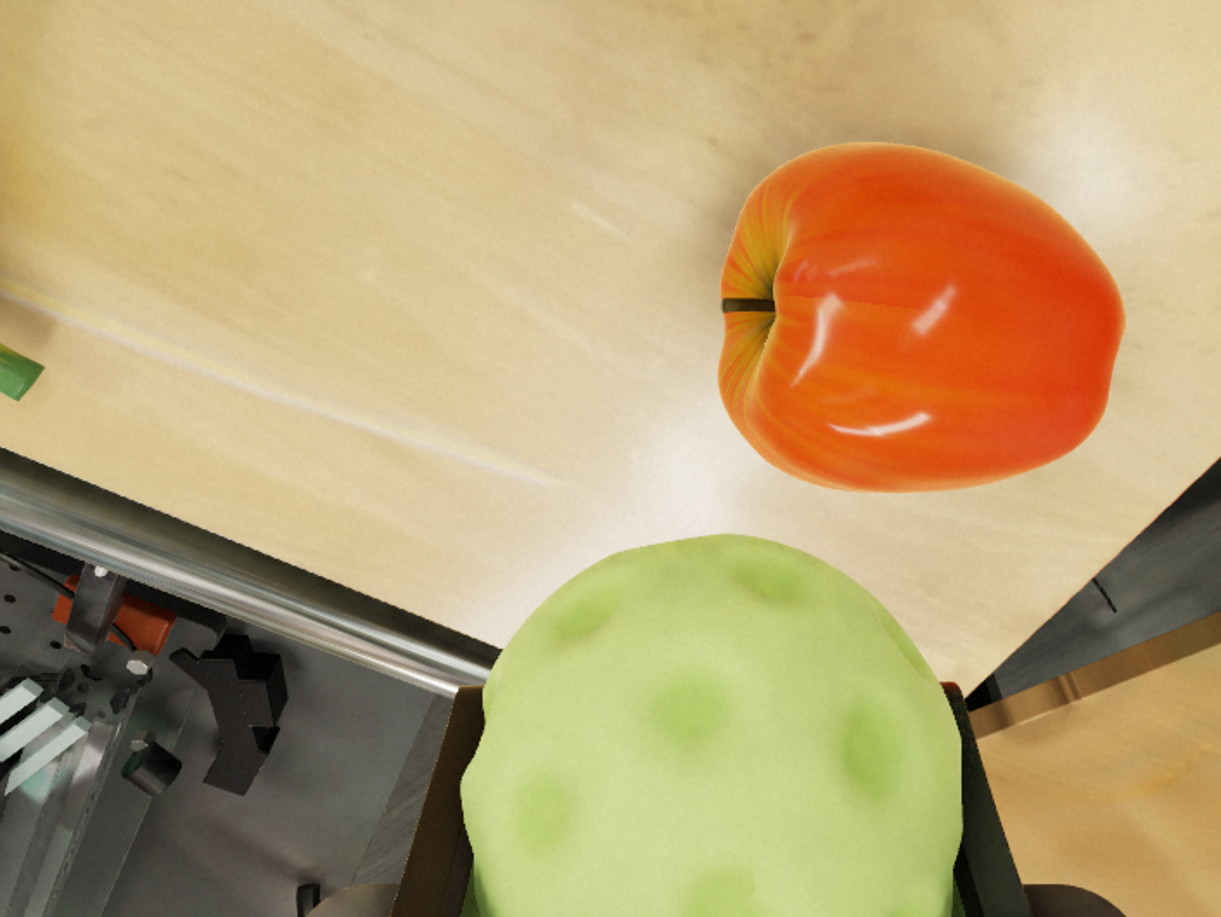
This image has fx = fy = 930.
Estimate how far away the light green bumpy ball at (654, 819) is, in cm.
10.3
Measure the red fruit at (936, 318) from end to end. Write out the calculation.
Actual size ≈ 8.5 cm
Opposite edges: (723, 314), (1125, 322)
Size in the image = √((1125 - 723)² + (322 - 314)²) = 402 px
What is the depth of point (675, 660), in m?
0.101
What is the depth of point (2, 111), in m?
0.225
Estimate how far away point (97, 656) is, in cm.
51.6
